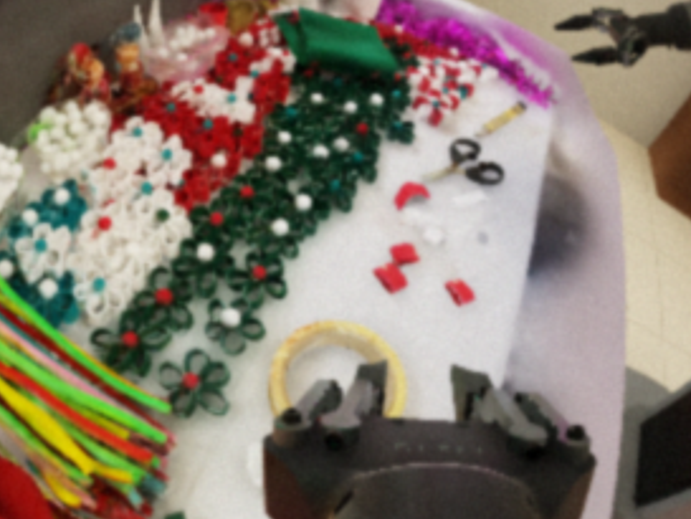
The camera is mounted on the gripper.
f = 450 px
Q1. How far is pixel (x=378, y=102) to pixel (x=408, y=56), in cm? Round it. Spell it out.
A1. Fifteen centimetres.

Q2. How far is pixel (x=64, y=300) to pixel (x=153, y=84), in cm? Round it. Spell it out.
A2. Twenty-six centimetres.

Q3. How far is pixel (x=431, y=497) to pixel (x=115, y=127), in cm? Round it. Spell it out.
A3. Forty-two centimetres.

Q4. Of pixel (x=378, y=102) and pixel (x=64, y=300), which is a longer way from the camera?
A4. Pixel (x=378, y=102).

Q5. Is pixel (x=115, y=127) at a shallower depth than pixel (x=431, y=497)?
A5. No.

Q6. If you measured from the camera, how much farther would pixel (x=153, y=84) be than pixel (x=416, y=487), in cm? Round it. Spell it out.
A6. Thirty-five centimetres.

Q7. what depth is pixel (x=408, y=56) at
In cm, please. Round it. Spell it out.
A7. Fifty-eight centimetres.

